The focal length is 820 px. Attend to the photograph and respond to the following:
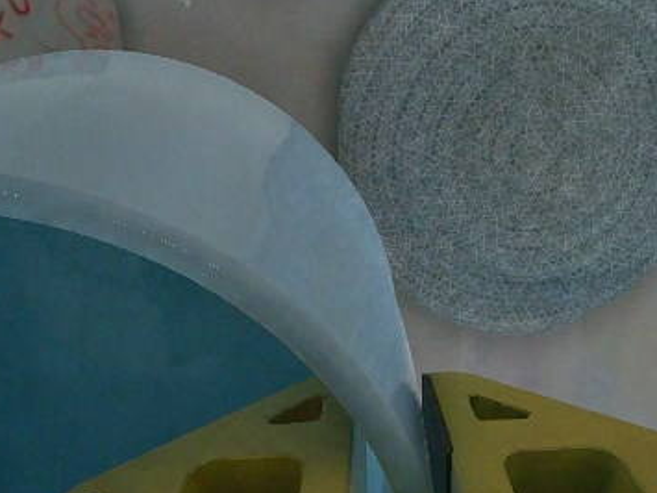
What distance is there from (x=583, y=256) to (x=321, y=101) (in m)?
0.08

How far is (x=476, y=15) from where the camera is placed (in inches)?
7.90

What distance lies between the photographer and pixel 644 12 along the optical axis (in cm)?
20.4

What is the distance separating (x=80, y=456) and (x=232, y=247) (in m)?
0.10

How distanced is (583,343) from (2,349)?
0.537ft

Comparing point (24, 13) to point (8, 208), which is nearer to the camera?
point (8, 208)

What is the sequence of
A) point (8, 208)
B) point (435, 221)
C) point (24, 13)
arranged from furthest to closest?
1. point (435, 221)
2. point (24, 13)
3. point (8, 208)

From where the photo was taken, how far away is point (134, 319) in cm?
14.8

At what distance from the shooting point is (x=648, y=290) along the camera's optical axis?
237mm

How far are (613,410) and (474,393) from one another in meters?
0.18

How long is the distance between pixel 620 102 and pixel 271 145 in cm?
13.3

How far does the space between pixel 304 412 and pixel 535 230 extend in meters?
0.15

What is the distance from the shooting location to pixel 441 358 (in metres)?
0.24

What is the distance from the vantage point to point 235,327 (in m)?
0.15

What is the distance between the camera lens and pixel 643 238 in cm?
22.5

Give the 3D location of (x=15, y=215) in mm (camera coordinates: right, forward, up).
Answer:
(-24, 65, 2)

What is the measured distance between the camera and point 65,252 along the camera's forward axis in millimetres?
144

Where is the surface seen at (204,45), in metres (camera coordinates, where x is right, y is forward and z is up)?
(-0.030, 0.203, 0.049)

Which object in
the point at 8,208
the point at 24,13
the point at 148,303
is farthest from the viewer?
the point at 24,13

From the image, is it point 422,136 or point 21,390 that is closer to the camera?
point 21,390

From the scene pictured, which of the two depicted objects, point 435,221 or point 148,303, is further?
point 435,221

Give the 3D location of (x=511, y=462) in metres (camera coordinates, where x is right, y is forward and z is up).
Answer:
(0.017, 0.074, -0.020)

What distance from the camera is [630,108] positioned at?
21.2 cm
